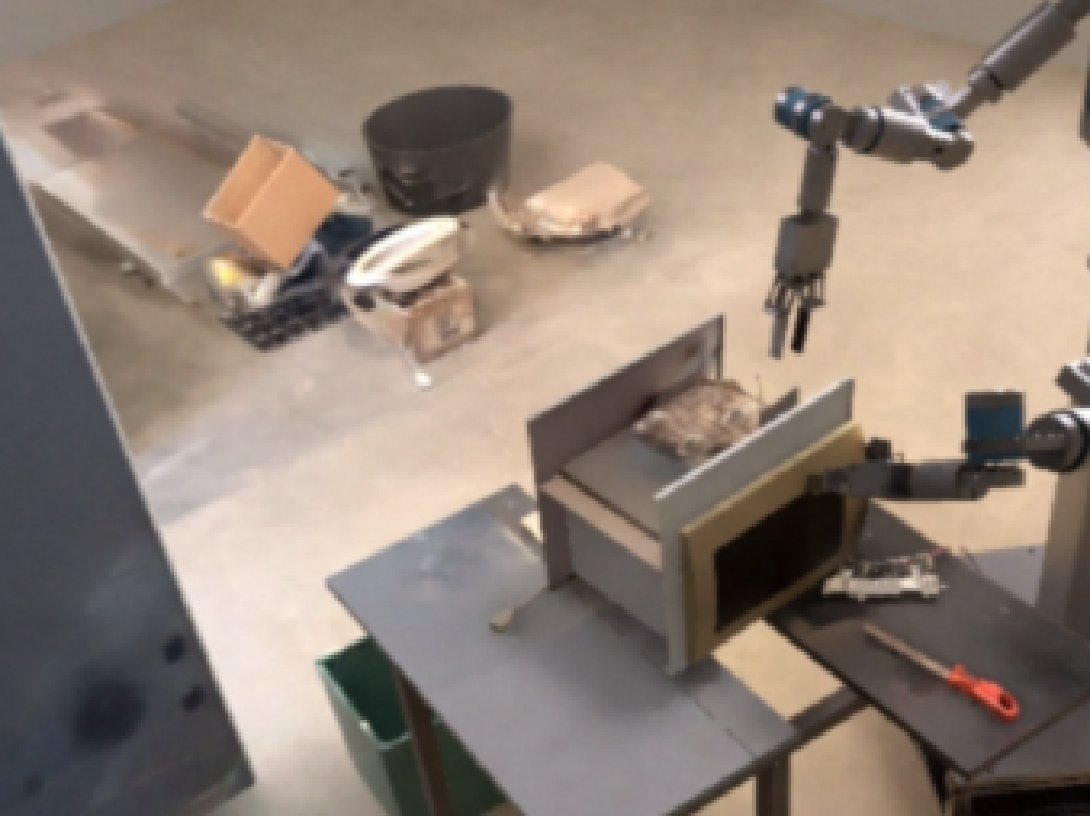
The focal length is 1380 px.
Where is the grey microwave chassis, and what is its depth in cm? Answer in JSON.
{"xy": [696, 557], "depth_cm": 175.9}
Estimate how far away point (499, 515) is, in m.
2.24
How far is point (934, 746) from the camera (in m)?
1.76
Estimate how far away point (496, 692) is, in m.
1.95
